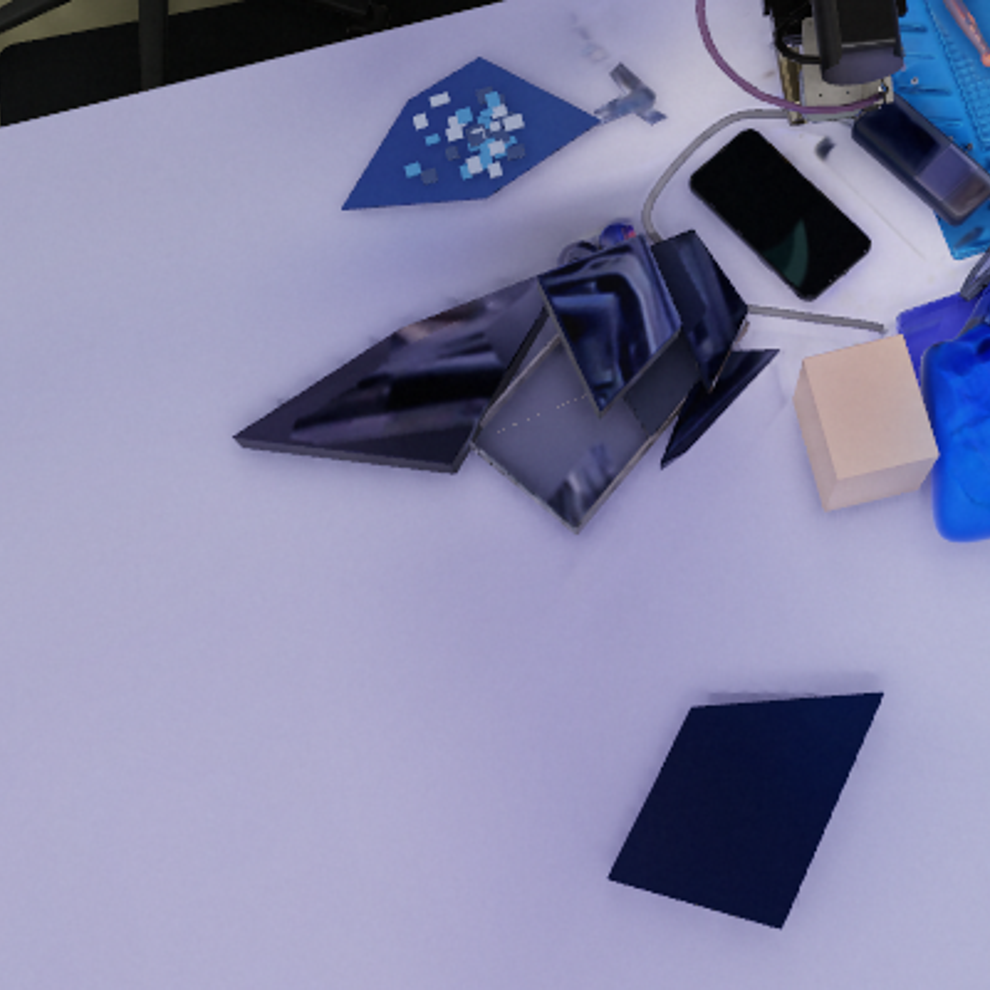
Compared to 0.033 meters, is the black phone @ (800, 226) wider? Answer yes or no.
Yes
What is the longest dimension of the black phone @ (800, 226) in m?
0.15 meters
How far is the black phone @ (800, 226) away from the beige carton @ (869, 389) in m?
0.21 meters
